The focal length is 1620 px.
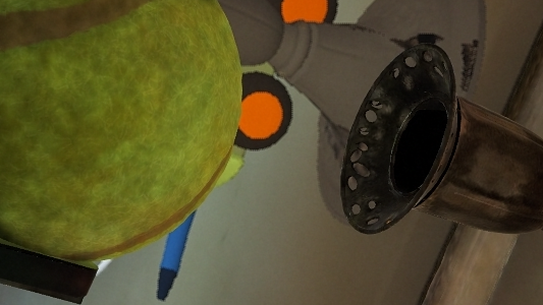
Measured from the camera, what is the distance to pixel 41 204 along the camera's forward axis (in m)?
0.277

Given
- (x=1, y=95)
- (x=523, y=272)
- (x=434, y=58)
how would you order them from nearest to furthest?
(x=1, y=95) < (x=434, y=58) < (x=523, y=272)

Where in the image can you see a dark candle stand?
(440,140)

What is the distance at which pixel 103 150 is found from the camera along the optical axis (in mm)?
272

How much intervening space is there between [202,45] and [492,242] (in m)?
0.185

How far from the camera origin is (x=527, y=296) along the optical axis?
434 mm

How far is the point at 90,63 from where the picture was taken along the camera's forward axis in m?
0.270

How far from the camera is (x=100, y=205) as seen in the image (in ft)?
0.912

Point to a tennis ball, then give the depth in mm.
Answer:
[95, 55], 270 mm

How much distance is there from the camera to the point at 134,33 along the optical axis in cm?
27.4

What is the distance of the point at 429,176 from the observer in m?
0.316

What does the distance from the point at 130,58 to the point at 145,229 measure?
3.3cm

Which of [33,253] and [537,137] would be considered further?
[537,137]

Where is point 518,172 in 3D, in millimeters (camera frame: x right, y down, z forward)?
(51, 4, 333)

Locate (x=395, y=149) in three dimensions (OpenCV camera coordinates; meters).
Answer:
(0.027, -0.001, 0.346)

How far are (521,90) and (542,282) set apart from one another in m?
0.053

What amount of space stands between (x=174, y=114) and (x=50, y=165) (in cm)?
2.3

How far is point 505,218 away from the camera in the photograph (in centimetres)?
33.7

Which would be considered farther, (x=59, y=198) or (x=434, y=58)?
(x=434, y=58)
